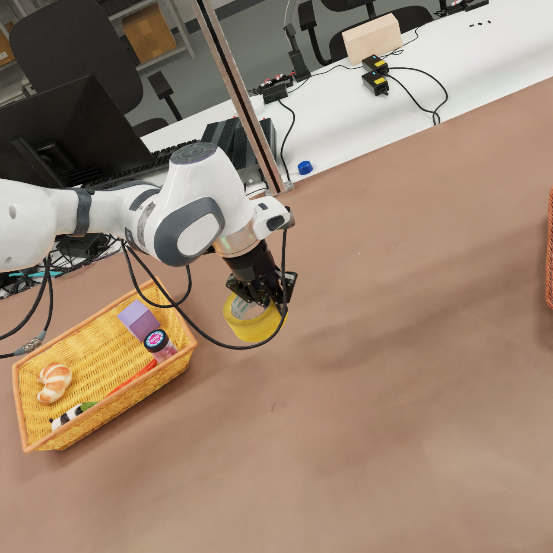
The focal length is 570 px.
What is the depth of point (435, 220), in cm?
127.4
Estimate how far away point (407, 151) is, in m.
1.487
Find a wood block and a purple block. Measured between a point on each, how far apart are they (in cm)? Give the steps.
Wood block: pixel (377, 37), depth ≈ 189.4 cm
Purple block: pixel (142, 325), depth ≈ 129.9 cm
Gap across the image ≈ 110.5 cm
Depth gap = 189.4 - 129.9 = 59.5 cm
Distance = √(gap across the image² + depth gap²) = √(110.5² + 59.5²) = 125.5 cm
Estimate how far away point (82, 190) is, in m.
0.807
